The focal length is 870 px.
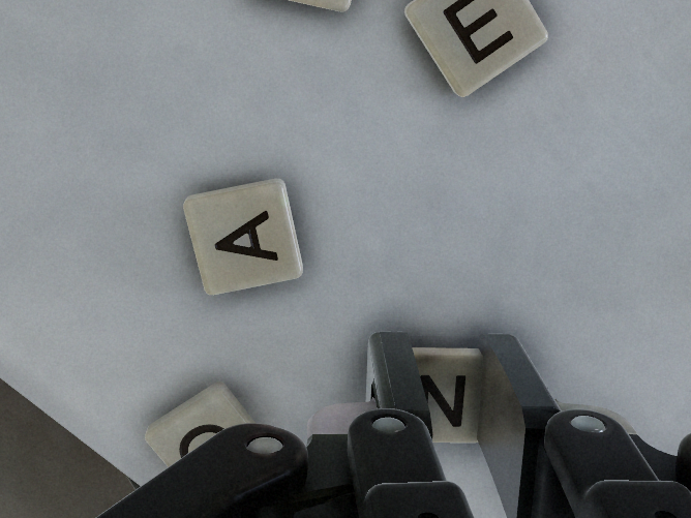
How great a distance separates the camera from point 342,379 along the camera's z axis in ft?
0.58

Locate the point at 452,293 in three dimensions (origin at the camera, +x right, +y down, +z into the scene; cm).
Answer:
(2.1, 0.7, 17.3)

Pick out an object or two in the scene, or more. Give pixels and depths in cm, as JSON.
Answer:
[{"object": "tile", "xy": [227, 237], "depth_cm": 16.2}]

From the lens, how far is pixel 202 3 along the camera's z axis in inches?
6.08

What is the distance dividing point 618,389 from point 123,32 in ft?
0.40

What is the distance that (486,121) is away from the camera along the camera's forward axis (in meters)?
0.16

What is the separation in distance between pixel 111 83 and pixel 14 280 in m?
0.04

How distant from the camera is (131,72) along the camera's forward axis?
0.516 feet

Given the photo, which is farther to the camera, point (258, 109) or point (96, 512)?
point (96, 512)

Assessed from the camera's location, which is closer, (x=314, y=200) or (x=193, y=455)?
(x=193, y=455)

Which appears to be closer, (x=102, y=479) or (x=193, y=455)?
(x=193, y=455)

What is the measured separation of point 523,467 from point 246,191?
2.70 inches

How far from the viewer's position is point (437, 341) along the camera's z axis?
0.578 feet

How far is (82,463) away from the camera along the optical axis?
28.2 centimetres

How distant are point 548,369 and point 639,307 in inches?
0.88

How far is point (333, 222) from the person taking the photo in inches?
6.60

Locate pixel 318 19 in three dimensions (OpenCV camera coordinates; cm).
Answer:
(-0.5, -4.3, 15.6)

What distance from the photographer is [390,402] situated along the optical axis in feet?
0.46
